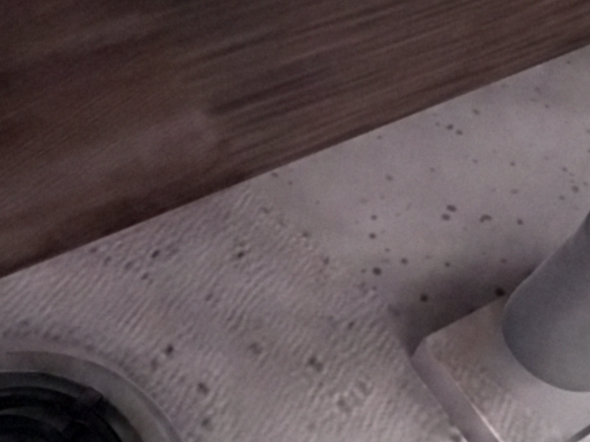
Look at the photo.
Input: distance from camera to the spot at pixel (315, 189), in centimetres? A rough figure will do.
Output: ~27 centimetres.
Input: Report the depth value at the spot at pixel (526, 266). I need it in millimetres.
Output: ~243 millimetres.
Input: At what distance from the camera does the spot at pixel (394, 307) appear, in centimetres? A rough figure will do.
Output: ~23 centimetres.
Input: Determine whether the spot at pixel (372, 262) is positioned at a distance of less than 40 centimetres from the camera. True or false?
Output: True.
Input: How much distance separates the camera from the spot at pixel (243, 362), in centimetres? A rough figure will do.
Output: ~21 centimetres.
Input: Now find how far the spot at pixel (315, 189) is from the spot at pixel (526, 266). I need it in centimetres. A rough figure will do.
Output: ~10 centimetres.
